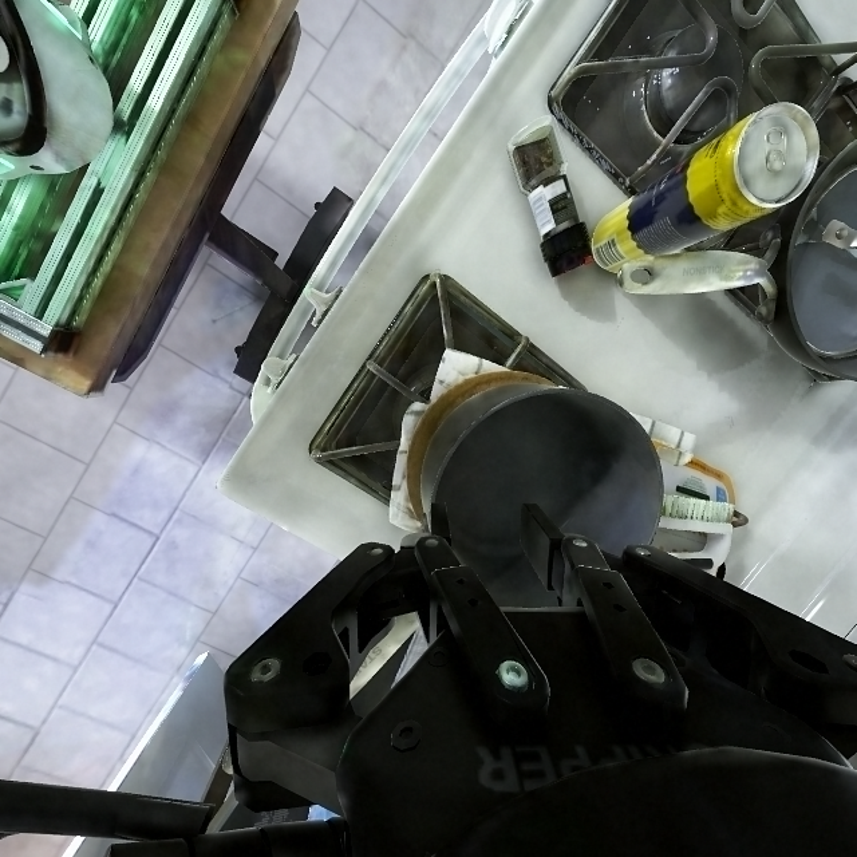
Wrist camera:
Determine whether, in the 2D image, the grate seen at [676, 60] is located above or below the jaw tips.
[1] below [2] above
[2]
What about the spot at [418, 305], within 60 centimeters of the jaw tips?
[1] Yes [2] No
[1]
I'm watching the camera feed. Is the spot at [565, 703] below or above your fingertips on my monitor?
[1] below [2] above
[1]
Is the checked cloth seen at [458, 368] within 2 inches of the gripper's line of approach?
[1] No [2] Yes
[1]
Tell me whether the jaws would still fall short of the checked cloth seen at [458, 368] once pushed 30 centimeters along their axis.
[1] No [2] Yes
[1]
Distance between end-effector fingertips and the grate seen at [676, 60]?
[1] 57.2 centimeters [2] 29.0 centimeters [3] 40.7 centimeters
[3]
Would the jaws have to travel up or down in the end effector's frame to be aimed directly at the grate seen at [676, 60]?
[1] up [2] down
[1]
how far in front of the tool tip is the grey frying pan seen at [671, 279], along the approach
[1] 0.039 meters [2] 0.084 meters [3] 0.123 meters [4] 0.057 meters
[2]
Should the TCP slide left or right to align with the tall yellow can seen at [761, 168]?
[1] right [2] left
[1]
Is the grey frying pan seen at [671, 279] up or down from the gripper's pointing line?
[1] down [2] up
[2]
